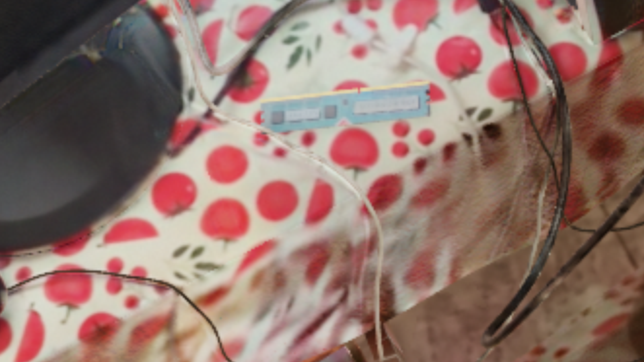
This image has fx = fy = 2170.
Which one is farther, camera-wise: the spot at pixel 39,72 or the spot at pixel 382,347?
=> The spot at pixel 382,347
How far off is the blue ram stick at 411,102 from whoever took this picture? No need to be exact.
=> Approximately 1.7 meters
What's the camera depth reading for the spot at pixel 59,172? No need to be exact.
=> Approximately 1.7 meters
